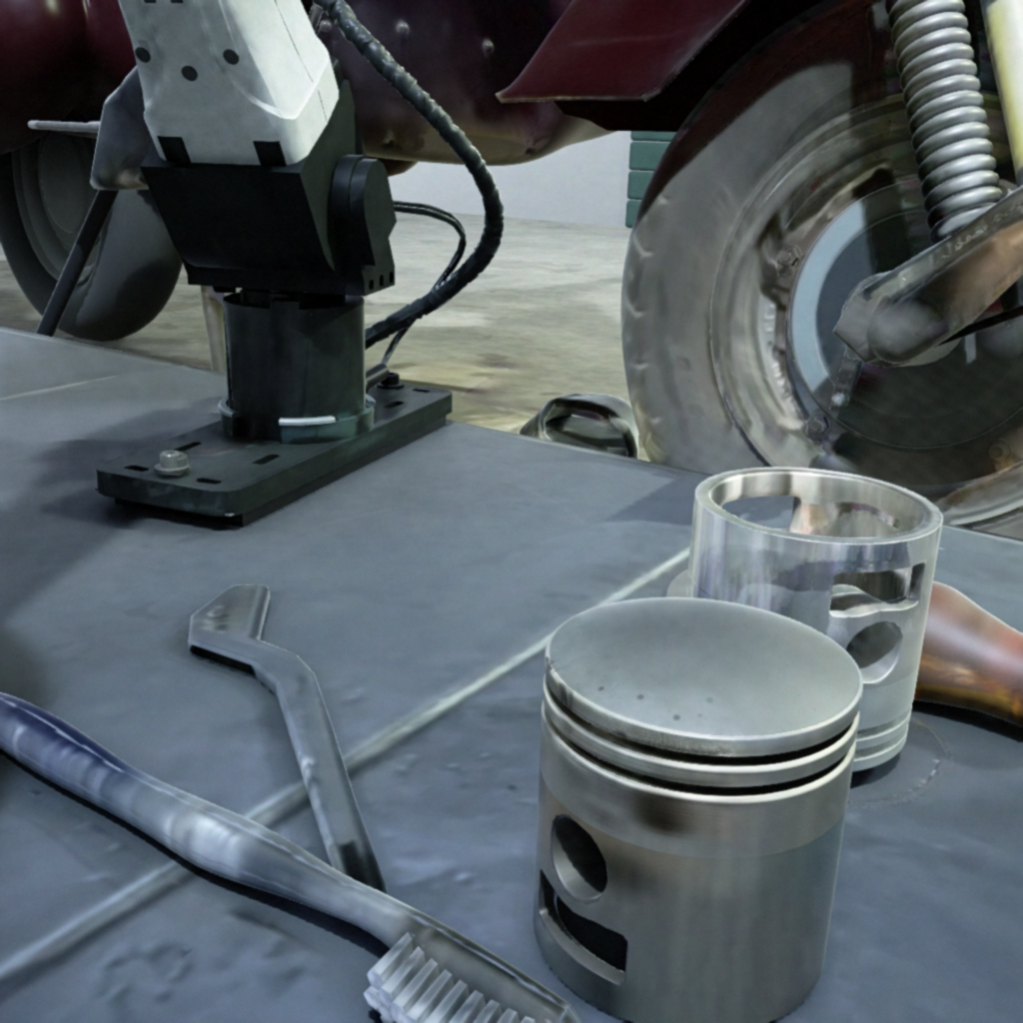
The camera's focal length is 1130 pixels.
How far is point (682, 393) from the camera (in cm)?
78.1
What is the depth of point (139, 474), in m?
0.44
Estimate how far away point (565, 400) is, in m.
1.08
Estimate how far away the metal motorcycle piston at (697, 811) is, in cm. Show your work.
Physical size ≈ 5.4 cm
Edge pixels: (537, 802), (845, 821)
Apparent size = √((845 - 537)² + (821 - 802)²) = 309 px
Distance from the camera = focal length · physical size / apparent size = 1130 · 5.4 / 309 = 19.7 cm
